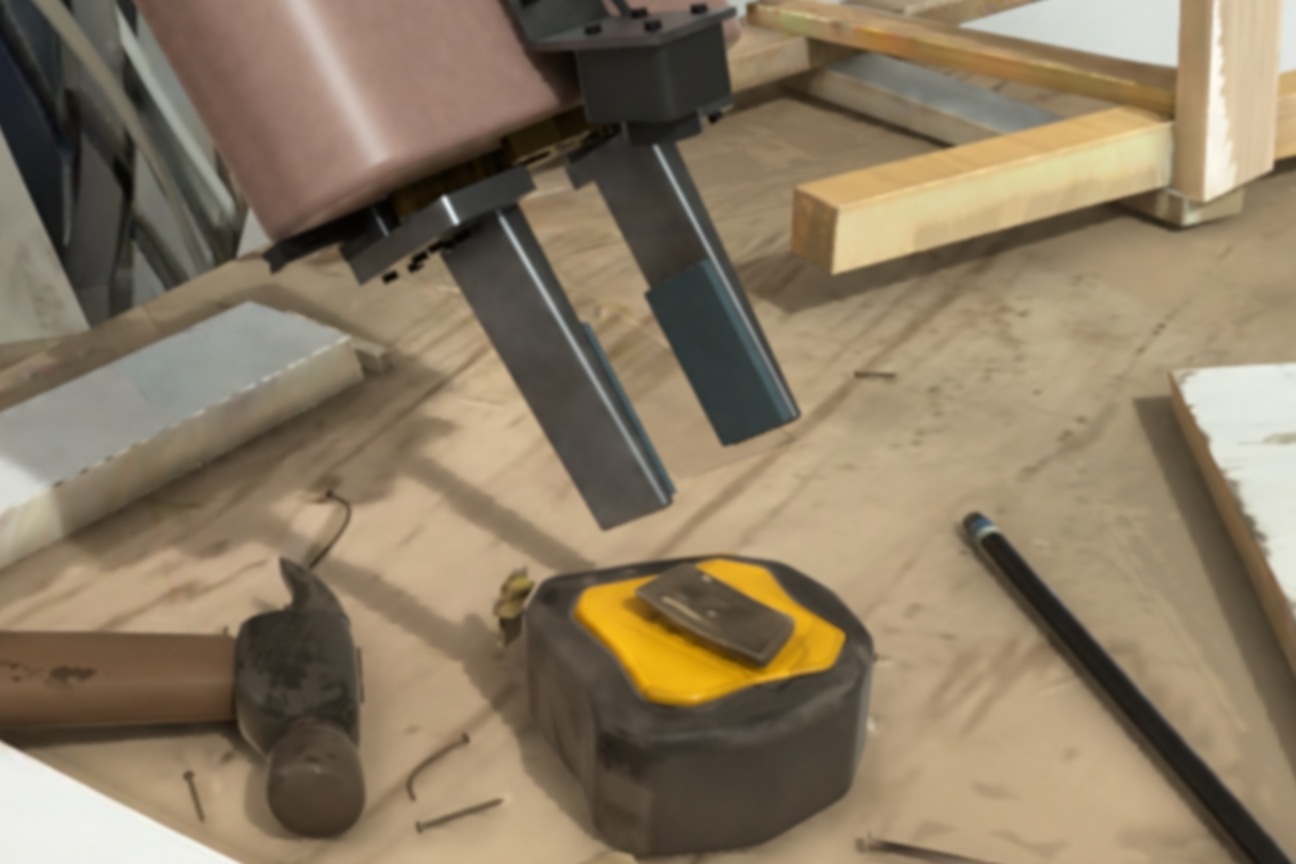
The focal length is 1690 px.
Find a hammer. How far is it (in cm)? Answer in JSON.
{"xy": [289, 654], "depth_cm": 42.9}
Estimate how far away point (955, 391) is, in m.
0.594
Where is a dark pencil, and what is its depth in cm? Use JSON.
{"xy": [1150, 716], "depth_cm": 42.2}
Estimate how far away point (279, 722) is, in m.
0.414
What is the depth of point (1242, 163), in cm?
70.0
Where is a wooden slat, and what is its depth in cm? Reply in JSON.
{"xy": [1116, 78], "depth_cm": 71.3}
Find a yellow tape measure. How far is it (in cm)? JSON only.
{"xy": [748, 710], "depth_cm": 38.3}
